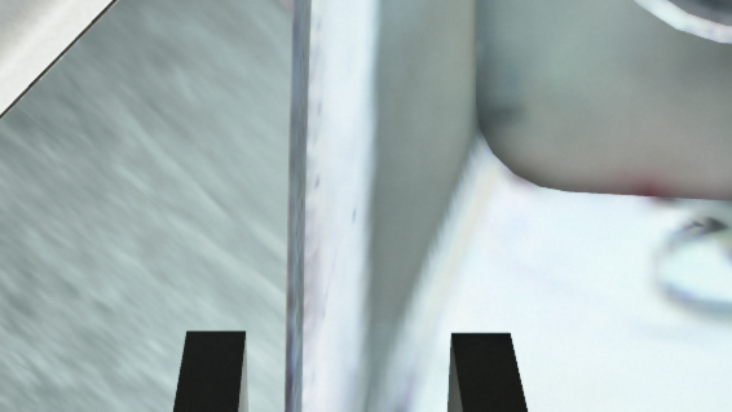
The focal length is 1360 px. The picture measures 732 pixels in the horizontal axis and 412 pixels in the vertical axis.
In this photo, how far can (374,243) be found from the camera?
0.491 feet

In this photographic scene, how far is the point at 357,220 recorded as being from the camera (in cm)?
13.9

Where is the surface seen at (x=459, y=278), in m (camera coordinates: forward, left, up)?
(0.206, -0.014, -0.011)

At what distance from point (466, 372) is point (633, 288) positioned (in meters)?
0.071

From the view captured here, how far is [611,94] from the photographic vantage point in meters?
0.234

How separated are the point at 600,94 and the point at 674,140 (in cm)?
1.5

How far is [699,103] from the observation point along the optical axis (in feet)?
0.761

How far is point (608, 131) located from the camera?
9.32 inches

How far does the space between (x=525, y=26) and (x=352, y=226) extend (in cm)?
10.3

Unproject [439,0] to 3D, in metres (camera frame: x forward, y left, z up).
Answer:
(0.184, -0.010, 0.028)

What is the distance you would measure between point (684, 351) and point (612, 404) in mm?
18

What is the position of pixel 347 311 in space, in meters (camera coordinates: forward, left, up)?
(0.139, 0.002, -0.011)

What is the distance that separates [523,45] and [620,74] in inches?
0.67

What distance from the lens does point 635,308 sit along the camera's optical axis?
8.27 inches

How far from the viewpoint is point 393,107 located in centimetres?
15.4

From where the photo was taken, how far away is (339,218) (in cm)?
13.2

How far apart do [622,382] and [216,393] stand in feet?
0.231

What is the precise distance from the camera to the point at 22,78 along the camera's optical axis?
39.61 inches
